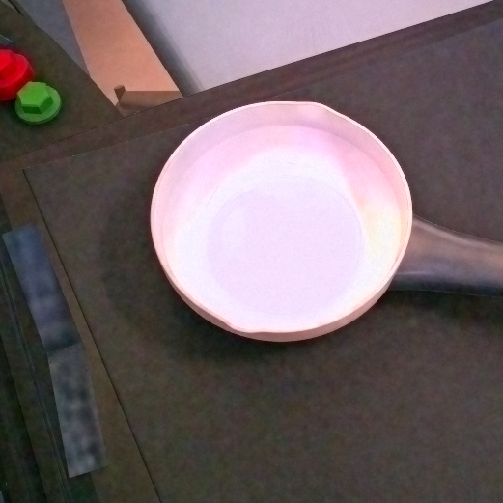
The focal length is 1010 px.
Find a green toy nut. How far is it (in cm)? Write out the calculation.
Pixel: (40, 103)
Edges: (16, 100), (60, 107)
Span in pixels = √((60 − 16)² + (107 − 100)²) = 45 px
True span ≈ 2.9 cm
Depth = focal length × true span ÷ span in pixels = 1010 × 2.9 ÷ 45 = 65.1 cm
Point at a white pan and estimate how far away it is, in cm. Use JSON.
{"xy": [290, 176], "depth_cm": 49.4}
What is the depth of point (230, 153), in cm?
48.8
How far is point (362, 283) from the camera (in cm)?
46.3
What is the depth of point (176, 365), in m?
0.448
